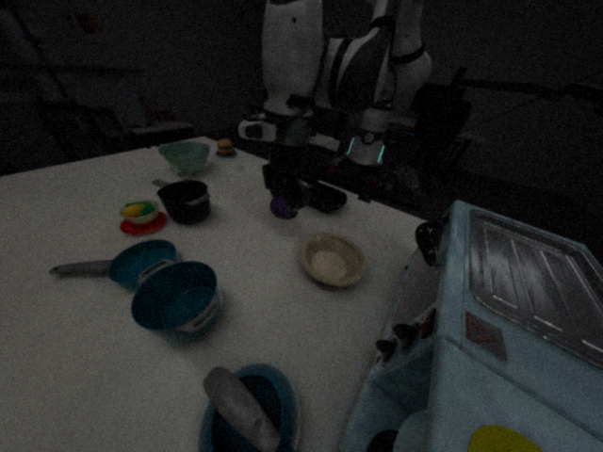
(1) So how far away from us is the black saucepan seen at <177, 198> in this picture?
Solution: roughly 0.531m
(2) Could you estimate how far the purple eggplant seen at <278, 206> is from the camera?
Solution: roughly 0.422m
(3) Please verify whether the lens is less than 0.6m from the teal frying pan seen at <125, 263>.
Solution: yes
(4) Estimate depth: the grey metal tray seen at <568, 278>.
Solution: roughly 0.235m
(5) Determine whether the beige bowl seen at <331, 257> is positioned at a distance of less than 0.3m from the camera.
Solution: no
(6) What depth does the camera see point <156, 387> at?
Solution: roughly 0.256m
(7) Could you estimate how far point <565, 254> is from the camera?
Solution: roughly 0.273m
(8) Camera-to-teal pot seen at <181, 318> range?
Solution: roughly 0.325m
